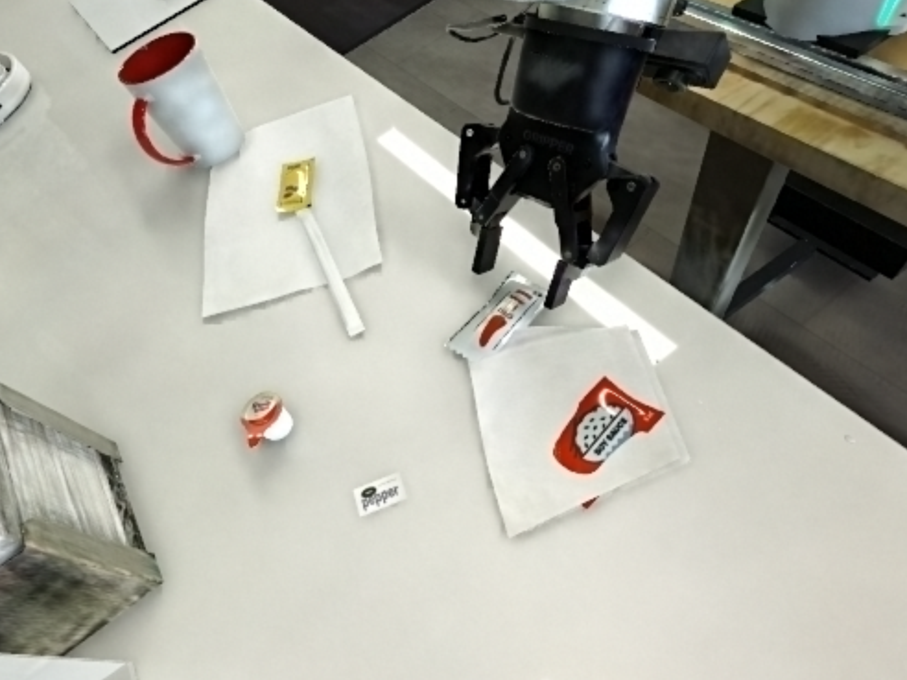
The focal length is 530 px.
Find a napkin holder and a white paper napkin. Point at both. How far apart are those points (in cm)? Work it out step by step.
Napkin holder: pixel (70, 568), depth ≈ 31.1 cm
White paper napkin: pixel (544, 375), depth ≈ 38.5 cm
Difference across the image ≈ 31.5 cm
Depth difference = 38.5 − 31.1 = 7.4 cm
Distance = √(difference across the image² + depth difference²) = √(31.5² + 7.4²) = 32.4 cm
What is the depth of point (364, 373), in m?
0.427
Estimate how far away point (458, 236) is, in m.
0.478
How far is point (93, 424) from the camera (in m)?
0.466
